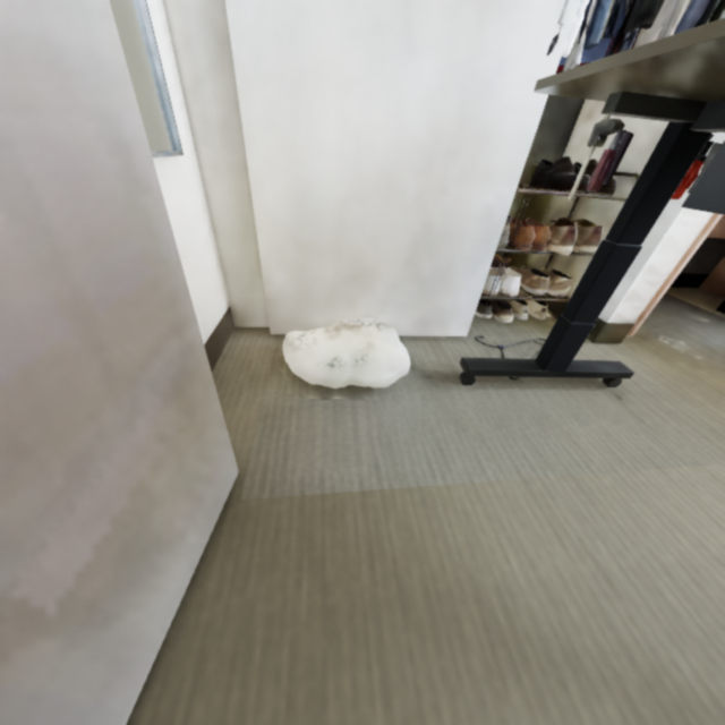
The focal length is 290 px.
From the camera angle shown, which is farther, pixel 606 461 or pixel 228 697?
pixel 606 461

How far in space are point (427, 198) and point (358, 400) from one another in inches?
25.37

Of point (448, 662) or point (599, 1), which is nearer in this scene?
point (448, 662)

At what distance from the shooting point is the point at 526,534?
582mm

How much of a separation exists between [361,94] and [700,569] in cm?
126.2

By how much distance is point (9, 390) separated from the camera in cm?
19.5

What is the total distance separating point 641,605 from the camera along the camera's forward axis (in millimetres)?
500

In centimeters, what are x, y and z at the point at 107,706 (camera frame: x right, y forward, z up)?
(-27.8, 31.2, -37.4)

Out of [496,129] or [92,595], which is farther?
[496,129]

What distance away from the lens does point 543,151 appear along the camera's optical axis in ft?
4.632

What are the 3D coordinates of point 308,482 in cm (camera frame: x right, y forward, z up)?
(-11.9, 63.6, -26.5)

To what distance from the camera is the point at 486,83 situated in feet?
2.383

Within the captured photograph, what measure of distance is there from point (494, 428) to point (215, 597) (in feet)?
2.373

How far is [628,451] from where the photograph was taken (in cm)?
77.6

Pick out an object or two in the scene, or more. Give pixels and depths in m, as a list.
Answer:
- shoe rack [547,192]: 1.031 m
- blue hanging garment [596,33]: 0.785 m
- white plastic bag [377,366]: 0.851 m

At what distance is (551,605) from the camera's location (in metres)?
0.490

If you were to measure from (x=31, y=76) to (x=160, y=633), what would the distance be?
602mm

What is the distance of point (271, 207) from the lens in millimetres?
842
